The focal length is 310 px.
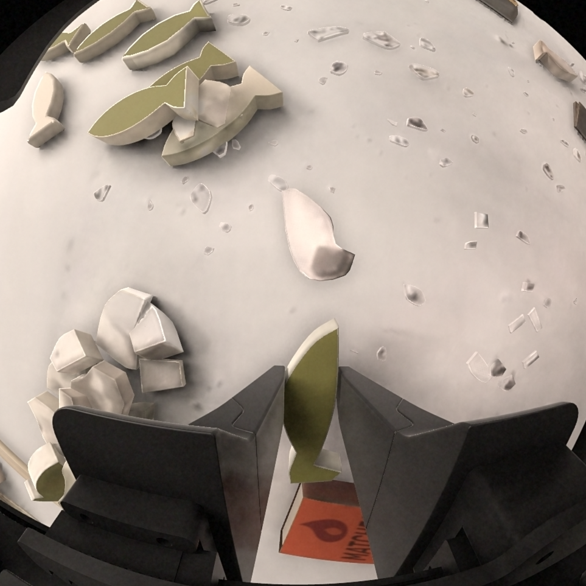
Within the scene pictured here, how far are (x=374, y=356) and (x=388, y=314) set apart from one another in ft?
0.061

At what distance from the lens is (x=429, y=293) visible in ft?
0.413

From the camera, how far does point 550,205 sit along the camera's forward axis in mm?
128

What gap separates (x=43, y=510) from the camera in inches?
4.76

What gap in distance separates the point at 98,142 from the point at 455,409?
0.225 metres

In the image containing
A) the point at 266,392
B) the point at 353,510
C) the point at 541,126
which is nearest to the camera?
the point at 266,392

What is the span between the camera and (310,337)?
0.104 metres

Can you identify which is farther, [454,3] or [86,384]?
[454,3]

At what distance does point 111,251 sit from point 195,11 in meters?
0.141

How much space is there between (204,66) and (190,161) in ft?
0.162

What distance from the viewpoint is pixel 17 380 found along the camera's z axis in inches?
4.79

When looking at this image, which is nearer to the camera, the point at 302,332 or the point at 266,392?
the point at 266,392

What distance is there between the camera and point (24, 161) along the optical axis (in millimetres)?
123

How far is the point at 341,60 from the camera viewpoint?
12.6cm

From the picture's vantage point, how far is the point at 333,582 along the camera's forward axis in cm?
12.4

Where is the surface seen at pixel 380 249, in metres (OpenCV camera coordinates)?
(0.037, -0.018, 0.126)

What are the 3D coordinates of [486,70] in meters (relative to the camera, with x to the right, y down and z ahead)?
(0.121, -0.139, 0.128)
